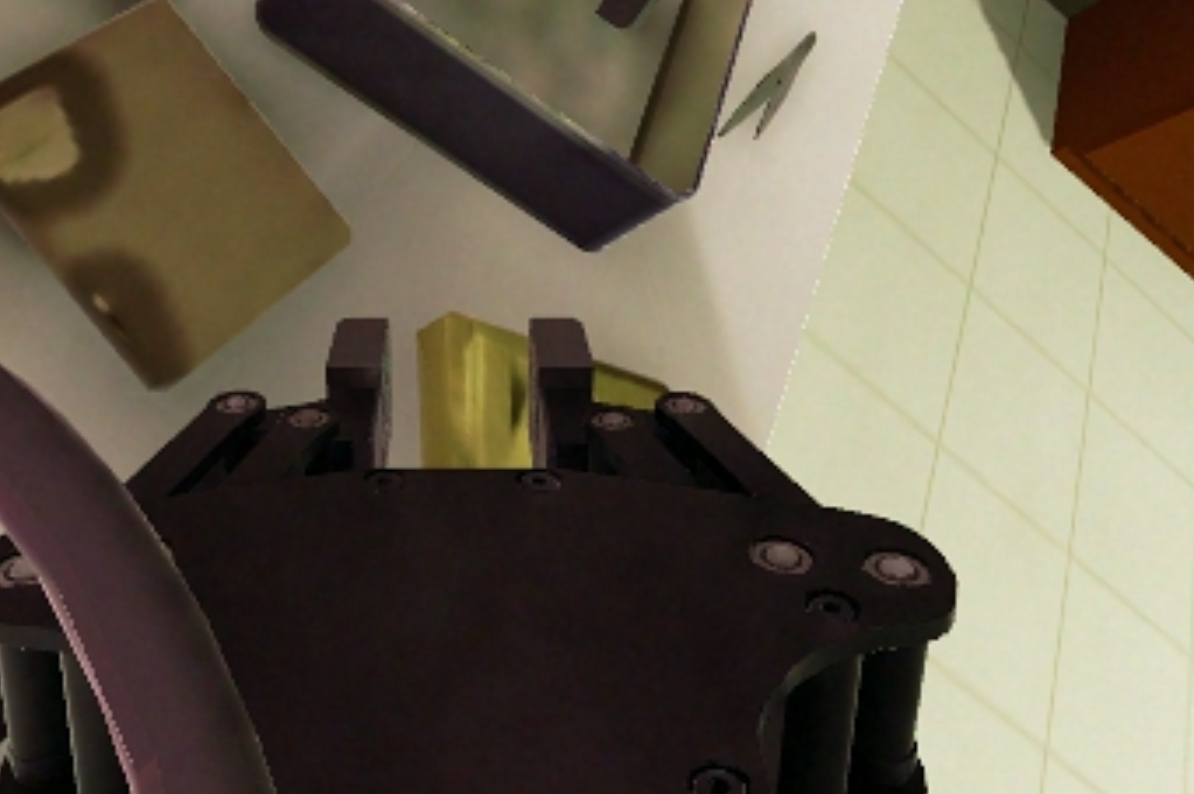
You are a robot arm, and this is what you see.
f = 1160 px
> Find the distance between the tan rectangular block and the camera. Tell me briefly.
The tan rectangular block sits about 11.0 in away.
> To grasp the tan rectangular block, what opening width is needed? Tell me briefly.
Roughly 3.3 in.
> What is the distance between the camera and the tweezers? Tell me briefly.
Approximately 17.9 in.
